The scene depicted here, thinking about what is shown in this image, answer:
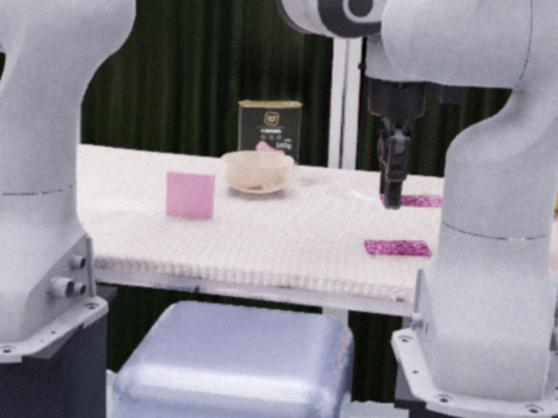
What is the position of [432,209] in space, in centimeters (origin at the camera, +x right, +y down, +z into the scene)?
(24.5, 0.0, 156.1)

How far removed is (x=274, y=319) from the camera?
100.9 cm

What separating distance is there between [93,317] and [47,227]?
0.111 metres

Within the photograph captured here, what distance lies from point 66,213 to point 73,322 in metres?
0.114

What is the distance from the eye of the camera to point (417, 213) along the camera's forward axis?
5.018ft

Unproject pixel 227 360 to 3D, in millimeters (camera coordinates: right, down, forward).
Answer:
(-47, 140, 910)

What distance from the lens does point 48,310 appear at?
101.2 centimetres

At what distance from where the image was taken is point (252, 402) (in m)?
0.866

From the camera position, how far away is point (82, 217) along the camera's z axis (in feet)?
4.681

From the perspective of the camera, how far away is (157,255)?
1278mm

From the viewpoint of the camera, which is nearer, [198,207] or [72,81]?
[72,81]

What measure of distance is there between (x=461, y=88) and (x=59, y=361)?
594mm

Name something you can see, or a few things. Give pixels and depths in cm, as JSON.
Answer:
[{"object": "magenta patterned card deck", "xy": [409, 247], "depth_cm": 135.0}, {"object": "beige bowl", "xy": [274, 173], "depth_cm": 155.7}, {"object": "pink block", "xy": [180, 197], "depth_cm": 144.4}]

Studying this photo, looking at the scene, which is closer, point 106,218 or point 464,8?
point 464,8

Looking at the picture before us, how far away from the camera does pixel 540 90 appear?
908 mm

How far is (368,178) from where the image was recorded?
1739 mm

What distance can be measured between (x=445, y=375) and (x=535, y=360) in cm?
8.2

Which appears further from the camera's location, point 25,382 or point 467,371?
point 25,382
